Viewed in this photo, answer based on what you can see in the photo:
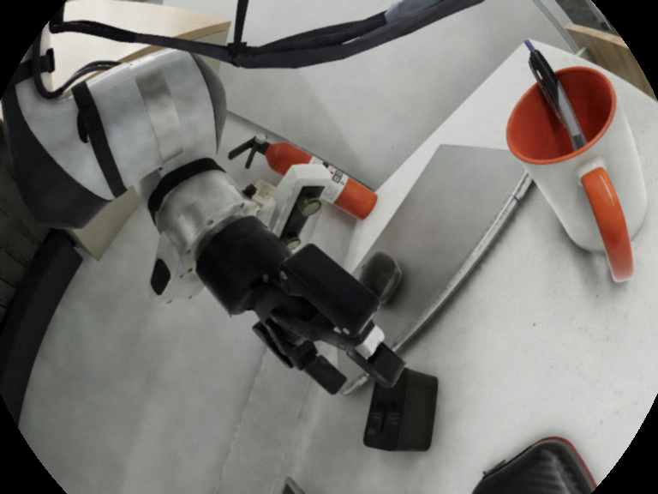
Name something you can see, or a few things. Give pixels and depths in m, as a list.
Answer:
- red fire extinguisher [355, 194]: 0.596 m
- pen [564, 103]: 0.083 m

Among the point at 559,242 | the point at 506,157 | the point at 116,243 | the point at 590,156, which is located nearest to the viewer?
the point at 590,156

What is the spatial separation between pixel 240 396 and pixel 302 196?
15.32 inches

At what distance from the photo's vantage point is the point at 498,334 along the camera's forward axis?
0.161 metres

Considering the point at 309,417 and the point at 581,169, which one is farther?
the point at 309,417

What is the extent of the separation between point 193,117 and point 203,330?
39.3 centimetres

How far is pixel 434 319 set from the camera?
0.242 metres

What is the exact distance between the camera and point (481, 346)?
17.0 centimetres

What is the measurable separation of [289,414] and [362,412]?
0.212 metres

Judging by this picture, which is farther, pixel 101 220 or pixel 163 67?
pixel 101 220

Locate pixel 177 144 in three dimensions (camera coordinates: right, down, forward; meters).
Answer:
(-0.109, -0.074, 0.146)

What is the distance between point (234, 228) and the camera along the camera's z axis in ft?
0.571

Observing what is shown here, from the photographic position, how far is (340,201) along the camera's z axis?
60.4 cm

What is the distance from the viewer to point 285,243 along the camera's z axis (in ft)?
0.872

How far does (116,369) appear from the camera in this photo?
293 mm

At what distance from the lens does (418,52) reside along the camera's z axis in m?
0.394

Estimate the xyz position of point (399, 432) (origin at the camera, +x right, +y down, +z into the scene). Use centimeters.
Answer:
(5.5, 14.4, 14.9)

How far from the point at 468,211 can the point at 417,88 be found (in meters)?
0.398
